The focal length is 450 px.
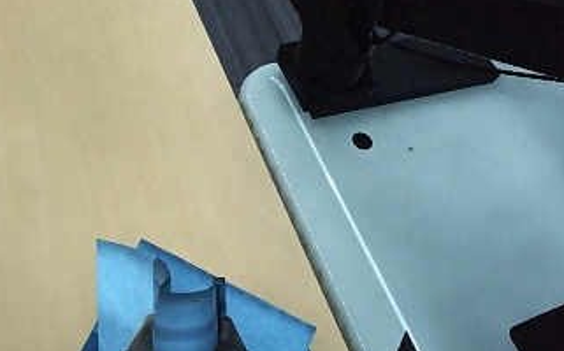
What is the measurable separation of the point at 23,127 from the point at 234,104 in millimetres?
173

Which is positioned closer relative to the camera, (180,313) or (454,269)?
(180,313)

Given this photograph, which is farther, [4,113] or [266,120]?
[266,120]

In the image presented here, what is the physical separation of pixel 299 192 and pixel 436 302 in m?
0.13

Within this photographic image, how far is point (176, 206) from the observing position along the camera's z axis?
333 millimetres

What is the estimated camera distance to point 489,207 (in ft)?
1.36

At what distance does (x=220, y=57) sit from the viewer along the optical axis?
4.590 ft

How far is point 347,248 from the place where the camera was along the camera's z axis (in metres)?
0.36

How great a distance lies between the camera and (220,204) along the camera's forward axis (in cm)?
34.3

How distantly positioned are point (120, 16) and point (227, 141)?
17.0cm

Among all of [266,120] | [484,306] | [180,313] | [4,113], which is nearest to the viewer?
[180,313]

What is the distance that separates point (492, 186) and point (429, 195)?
0.07m

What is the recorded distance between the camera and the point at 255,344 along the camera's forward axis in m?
0.20

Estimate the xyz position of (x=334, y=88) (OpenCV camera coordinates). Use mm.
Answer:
(43, -76, 397)

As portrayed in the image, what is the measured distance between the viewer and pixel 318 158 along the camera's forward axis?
1.292ft

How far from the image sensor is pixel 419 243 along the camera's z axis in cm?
37.7

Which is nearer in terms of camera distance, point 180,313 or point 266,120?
point 180,313

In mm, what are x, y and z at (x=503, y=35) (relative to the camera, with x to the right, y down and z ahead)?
(142, -92, 311)

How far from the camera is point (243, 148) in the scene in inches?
14.78

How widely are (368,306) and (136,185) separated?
0.19 m

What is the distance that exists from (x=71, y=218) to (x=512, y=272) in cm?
34.2

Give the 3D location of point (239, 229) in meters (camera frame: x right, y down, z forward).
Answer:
(-0.033, 0.040, 0.338)

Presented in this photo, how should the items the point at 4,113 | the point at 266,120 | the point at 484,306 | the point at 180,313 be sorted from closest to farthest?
the point at 180,313, the point at 4,113, the point at 484,306, the point at 266,120
